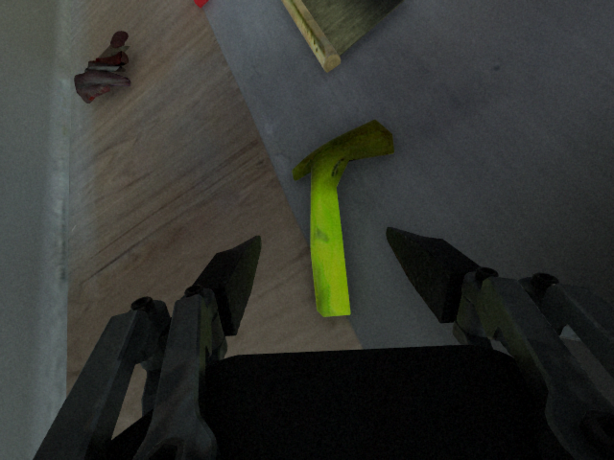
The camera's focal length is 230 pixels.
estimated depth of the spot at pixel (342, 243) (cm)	16
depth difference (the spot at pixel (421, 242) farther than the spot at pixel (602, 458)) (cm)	7
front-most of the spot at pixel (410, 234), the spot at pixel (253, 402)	spot at pixel (253, 402)
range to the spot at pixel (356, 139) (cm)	17
